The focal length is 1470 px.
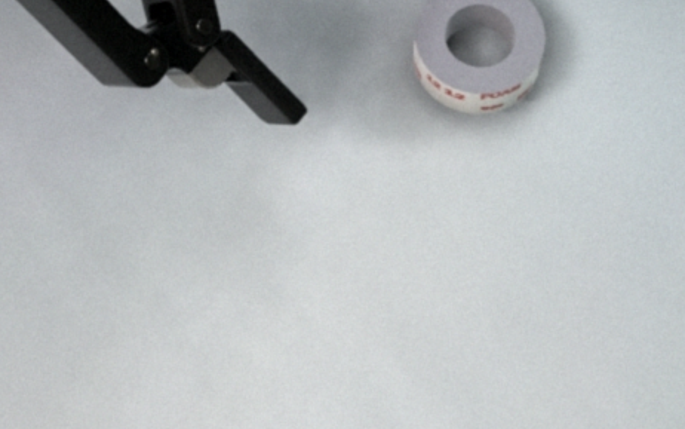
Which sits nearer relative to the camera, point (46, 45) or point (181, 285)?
point (181, 285)

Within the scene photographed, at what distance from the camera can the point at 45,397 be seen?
0.487 metres

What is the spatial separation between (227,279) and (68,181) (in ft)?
0.219

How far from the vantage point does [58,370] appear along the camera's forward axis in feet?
1.608

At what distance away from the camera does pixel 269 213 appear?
0.511m

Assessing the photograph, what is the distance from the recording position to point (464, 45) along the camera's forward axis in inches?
21.05

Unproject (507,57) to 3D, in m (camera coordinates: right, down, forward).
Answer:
(0.058, -0.055, 0.513)

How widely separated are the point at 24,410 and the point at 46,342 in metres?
0.024

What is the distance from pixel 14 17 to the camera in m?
0.540

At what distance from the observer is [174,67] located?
0.438 metres

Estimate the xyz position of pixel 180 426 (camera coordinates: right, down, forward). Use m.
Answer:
(-0.053, 0.069, 0.483)

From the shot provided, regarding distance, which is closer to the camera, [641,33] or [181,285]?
[181,285]

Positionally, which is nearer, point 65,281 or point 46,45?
point 65,281

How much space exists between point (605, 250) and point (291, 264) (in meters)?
0.108

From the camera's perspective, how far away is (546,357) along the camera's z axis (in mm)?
491

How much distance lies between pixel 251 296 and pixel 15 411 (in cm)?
8.6

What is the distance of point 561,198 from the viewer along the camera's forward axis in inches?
20.15
